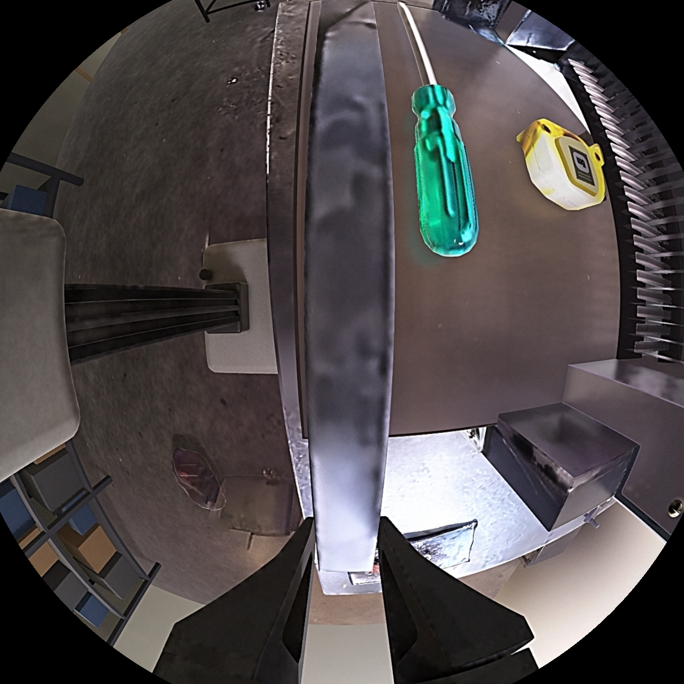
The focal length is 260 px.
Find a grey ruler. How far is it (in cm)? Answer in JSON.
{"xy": [342, 487], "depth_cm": 8.7}
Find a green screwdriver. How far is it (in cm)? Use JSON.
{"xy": [441, 157], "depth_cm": 8.4}
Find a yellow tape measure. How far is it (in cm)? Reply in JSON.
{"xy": [546, 148], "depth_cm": 8.0}
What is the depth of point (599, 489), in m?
0.065
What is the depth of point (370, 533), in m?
0.091
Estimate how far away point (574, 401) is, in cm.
11.2
